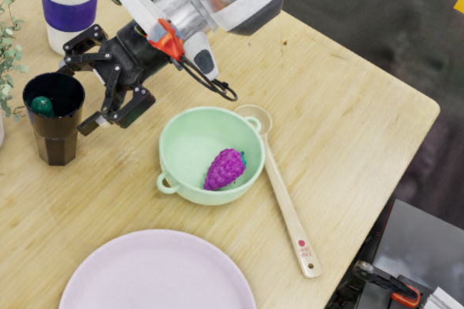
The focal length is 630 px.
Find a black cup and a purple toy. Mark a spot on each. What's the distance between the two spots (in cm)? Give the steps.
Black cup: pixel (53, 142), depth ≈ 85.0 cm
Purple toy: pixel (233, 163), depth ≈ 92.1 cm
Gap across the image ≈ 24.2 cm
Depth gap = 92.1 - 85.0 = 7.1 cm
Straight-line distance = sqrt(gap across the image^2 + depth gap^2) = sqrt(24.2^2 + 7.1^2) = 25.2 cm
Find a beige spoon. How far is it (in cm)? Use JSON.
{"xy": [278, 184], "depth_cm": 94.1}
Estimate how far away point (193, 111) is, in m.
0.950
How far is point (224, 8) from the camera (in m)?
0.738
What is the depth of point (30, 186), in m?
0.877
